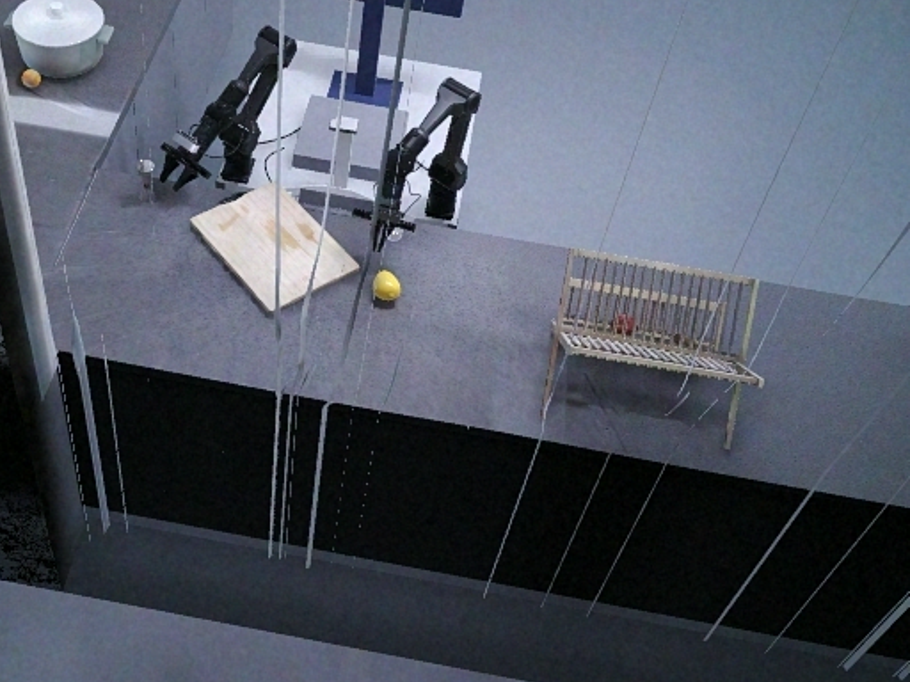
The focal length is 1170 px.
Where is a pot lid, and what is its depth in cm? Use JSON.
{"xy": [43, 16], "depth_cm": 333.7}
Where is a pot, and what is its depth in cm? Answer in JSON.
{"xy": [47, 55], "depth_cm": 331.2}
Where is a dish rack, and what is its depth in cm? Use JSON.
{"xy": [654, 348], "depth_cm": 269.2}
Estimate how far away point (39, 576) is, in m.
3.162
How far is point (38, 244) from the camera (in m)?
2.973
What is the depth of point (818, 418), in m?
2.790
